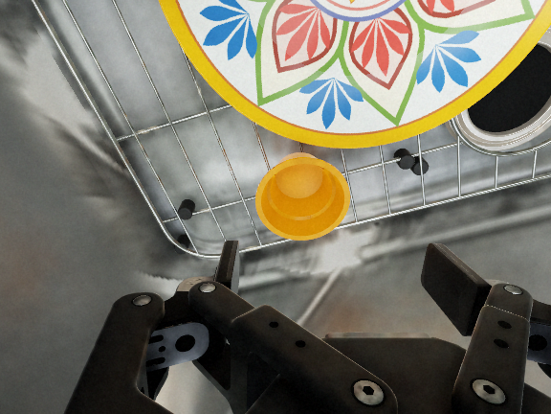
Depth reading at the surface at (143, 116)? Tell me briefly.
It's roughly 12.3 in from the lens.
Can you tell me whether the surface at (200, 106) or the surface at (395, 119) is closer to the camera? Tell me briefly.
Going with the surface at (395, 119).
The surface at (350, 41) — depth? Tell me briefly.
It's about 9.9 in away.
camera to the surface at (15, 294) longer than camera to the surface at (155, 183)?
No.
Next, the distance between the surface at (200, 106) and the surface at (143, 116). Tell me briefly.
The distance is about 2.1 in.
